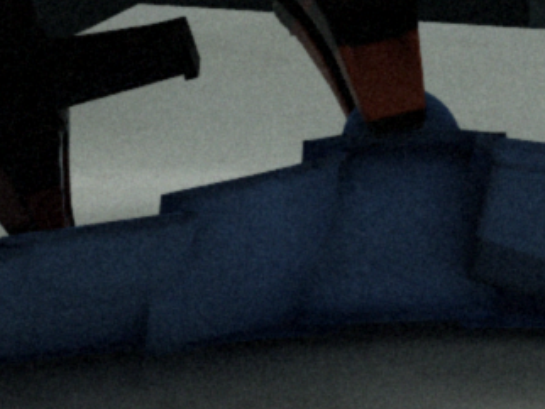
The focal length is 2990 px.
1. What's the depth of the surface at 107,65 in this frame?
Looks like 1.157m.
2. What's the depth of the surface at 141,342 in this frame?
Looks like 1.141m.
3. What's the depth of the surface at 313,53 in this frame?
Looks like 1.179m.
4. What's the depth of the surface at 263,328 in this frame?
Looks like 1.159m.
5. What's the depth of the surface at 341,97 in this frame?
Looks like 1.169m.
